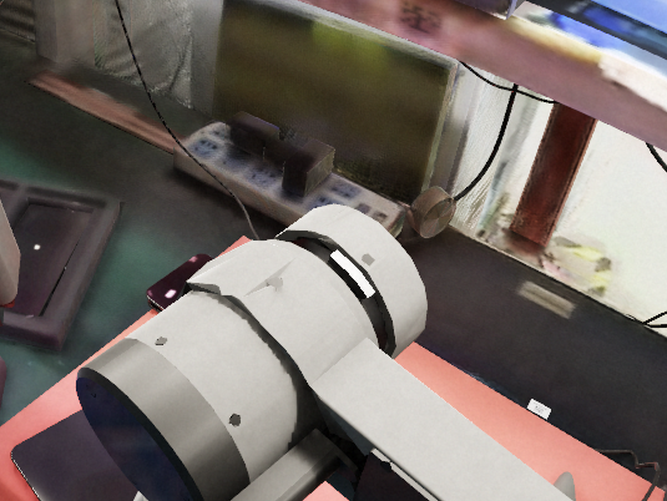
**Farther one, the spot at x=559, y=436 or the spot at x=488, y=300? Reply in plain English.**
The spot at x=488, y=300, I'd say.

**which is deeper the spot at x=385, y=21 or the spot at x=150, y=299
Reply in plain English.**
That would be the spot at x=150, y=299.

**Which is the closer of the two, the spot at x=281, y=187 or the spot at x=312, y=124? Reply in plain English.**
The spot at x=281, y=187, it seems.

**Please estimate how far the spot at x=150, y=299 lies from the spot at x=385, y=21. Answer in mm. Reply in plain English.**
About 341 mm.

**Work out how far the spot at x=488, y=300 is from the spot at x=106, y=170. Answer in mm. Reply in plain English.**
They're about 482 mm apart.

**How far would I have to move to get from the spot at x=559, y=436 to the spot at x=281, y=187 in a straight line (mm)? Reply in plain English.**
422 mm or so.

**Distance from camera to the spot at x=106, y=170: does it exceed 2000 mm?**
no

